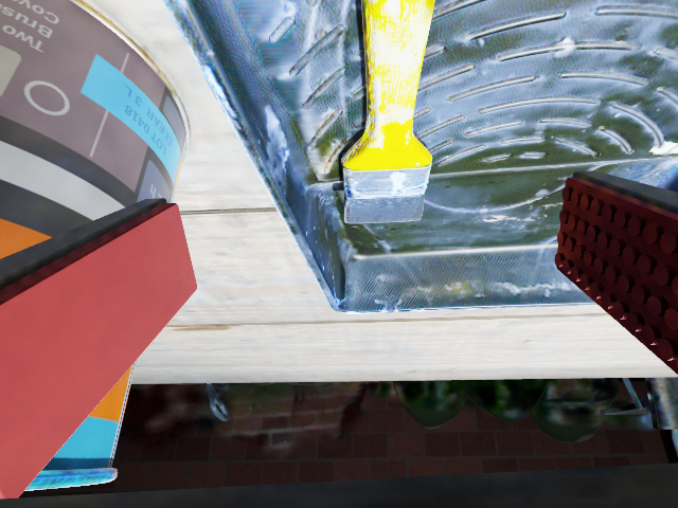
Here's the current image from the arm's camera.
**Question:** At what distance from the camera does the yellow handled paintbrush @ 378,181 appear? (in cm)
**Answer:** 20.6 centimeters.

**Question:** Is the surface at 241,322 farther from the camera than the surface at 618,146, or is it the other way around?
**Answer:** The surface at 241,322.

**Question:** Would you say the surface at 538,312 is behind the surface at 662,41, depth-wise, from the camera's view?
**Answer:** Yep.

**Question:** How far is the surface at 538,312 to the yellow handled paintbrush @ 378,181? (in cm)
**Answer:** 40.7 centimeters.

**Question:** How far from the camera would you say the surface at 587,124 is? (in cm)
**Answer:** 17.8 centimeters.

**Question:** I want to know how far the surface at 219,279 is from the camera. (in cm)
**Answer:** 42.7 centimeters.

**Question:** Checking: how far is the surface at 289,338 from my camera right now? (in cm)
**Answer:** 63.0 centimeters.

